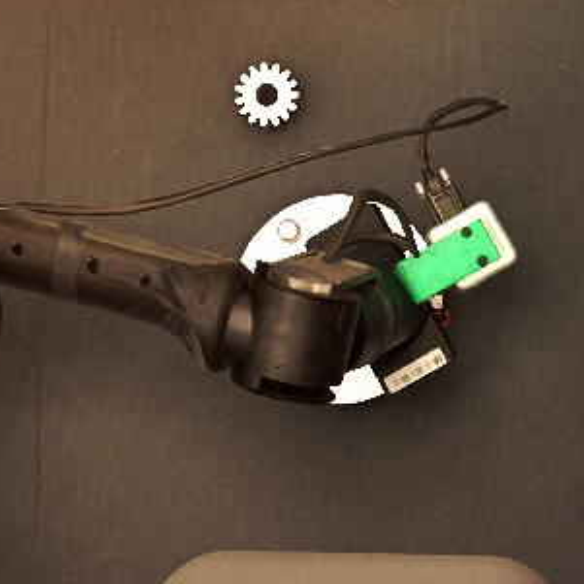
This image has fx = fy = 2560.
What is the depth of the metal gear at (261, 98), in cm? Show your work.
Real span ≈ 4.1 cm
Opposite edges: (240, 109), (296, 81)
Span in pixels = √((296 - 240)² + (109 - 81)²) = 63 px
Distance = focal length · real span / span in pixels = 2560 · 4.1 / 63 = 166.6 cm
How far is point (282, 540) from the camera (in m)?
1.681
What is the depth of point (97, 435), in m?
1.687
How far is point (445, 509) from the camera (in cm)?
168.0
